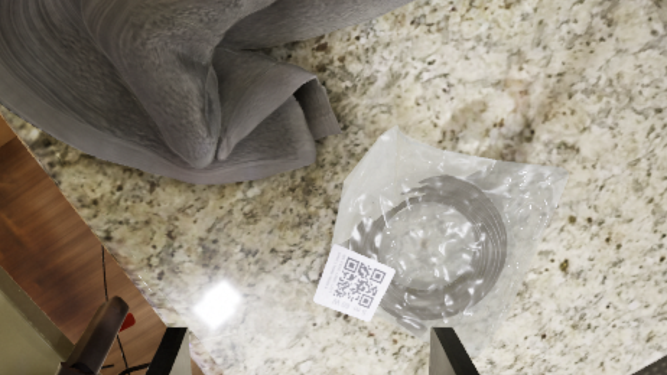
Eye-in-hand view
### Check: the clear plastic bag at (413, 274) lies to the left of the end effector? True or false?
False.

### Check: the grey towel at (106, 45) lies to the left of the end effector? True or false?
True.

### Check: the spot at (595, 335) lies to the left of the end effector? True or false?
False.

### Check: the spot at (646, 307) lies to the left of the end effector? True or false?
False.

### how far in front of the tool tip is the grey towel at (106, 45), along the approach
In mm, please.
133 mm.

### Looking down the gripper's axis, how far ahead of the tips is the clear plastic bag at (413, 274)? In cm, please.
21.0 cm.

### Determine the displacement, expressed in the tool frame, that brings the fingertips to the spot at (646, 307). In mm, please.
Right by 304 mm / down by 110 mm / forward by 233 mm.

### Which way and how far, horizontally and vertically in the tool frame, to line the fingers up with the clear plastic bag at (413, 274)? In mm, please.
Right by 90 mm / down by 69 mm.

